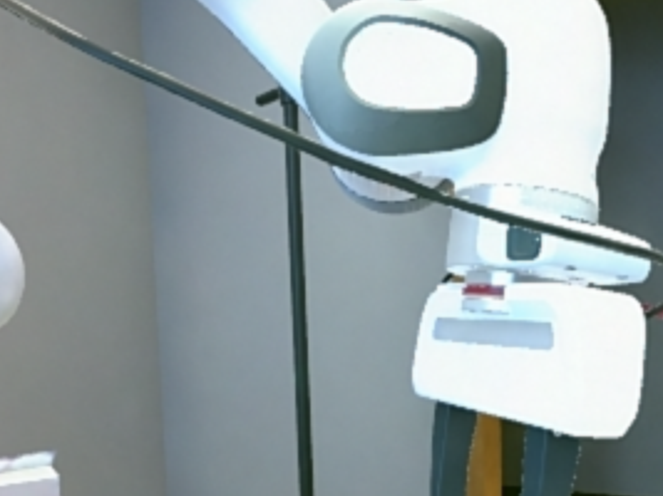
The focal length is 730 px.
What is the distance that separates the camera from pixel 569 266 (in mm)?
351

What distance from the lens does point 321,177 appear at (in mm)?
2233

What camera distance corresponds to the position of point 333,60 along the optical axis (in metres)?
0.408

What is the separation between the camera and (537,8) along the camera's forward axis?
409 mm

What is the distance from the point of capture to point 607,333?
1.090ft

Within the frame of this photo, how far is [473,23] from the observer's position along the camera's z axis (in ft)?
1.341

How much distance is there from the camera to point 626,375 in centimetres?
33.1

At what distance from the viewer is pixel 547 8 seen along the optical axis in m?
0.408
